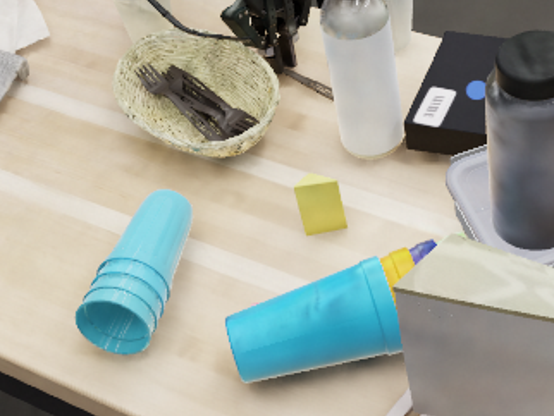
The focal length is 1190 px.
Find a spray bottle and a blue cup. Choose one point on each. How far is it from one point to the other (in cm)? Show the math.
Spray bottle: at (358, 79), depth ≈ 121.8 cm
Blue cup: at (341, 332), depth ≈ 105.6 cm
Offset in the image plane ≈ 23.3 cm
Depth offset = 121.8 − 105.6 = 16.2 cm
Distance = √(offset in the image plane² + depth offset²) = √(23.3² + 16.2²) = 28.4 cm
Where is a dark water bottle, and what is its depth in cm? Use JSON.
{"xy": [520, 159], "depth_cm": 100.9}
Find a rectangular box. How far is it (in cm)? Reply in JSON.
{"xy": [468, 298], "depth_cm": 88.0}
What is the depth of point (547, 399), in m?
0.936
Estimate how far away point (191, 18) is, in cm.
153.0
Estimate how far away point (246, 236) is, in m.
1.243
